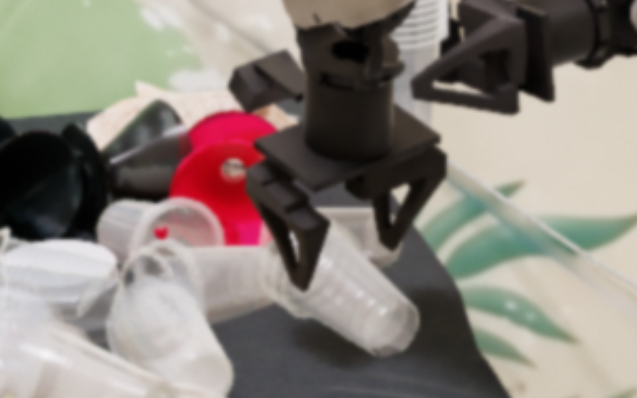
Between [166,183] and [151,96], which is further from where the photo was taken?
[151,96]

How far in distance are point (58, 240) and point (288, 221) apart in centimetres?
28.7

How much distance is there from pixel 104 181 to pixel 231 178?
105 millimetres

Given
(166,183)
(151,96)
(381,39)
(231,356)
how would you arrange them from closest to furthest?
(381,39) → (231,356) → (166,183) → (151,96)

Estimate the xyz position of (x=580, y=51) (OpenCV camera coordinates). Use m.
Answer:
(0.187, -0.105, 2.088)

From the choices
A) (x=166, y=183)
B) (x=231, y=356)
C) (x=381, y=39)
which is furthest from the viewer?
(x=166, y=183)

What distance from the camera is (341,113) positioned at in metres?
1.836

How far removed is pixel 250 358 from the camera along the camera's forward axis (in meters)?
1.923

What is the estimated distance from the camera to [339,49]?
185.5 centimetres

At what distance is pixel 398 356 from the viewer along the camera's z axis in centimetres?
192.1

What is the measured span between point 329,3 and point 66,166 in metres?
0.422

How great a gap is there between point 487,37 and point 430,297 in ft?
0.600

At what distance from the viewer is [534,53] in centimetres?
204.8

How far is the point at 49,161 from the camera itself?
6.954 feet

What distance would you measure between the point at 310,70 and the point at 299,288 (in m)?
0.160

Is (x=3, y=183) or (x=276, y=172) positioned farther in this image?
(x=3, y=183)

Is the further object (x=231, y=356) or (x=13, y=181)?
(x=13, y=181)

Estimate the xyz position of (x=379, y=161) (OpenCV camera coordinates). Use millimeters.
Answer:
(39, -23, 1859)

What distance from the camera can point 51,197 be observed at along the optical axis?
2127 millimetres

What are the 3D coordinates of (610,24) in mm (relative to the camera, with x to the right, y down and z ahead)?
(212, -127, 2132)

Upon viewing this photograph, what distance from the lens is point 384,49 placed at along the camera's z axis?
1.844 metres

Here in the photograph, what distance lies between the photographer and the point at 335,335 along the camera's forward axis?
76.97 inches

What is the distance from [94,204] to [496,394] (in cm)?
38.9
